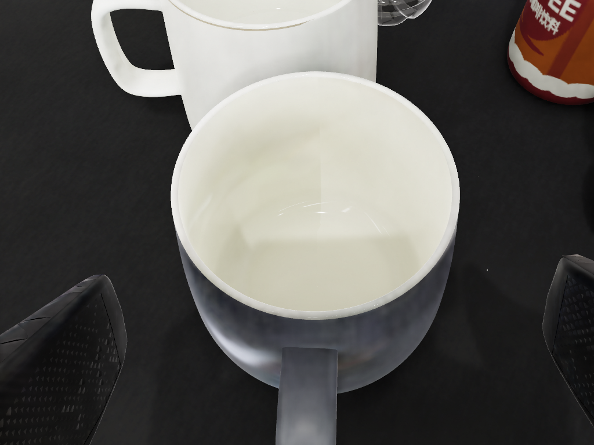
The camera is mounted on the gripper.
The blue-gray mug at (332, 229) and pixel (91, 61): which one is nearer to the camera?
The blue-gray mug at (332, 229)
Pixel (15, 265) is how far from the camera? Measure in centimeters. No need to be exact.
Roughly 23 centimeters
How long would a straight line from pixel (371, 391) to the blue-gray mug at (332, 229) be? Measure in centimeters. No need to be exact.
Roughly 7 centimeters
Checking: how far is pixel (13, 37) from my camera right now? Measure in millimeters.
Roughly 301 millimeters
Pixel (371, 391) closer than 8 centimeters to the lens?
No
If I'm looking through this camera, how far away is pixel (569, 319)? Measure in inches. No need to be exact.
Roughly 4 inches
